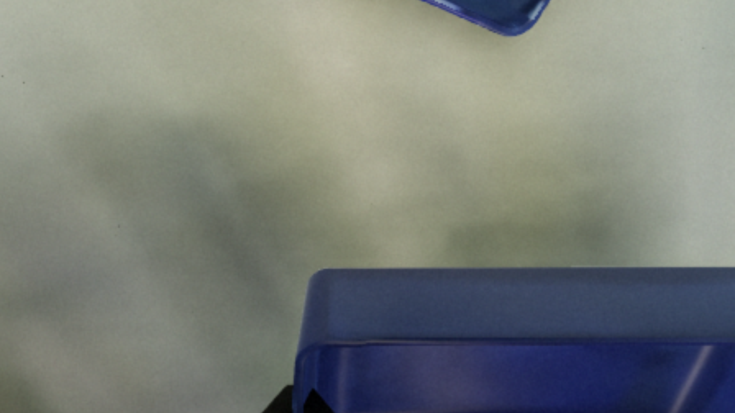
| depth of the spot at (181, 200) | 0.19 m |
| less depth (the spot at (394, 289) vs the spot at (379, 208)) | the spot at (394, 289) |
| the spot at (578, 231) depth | 0.22 m |
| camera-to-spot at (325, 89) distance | 0.18 m |
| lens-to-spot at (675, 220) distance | 0.23 m |
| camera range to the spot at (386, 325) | 0.12 m |
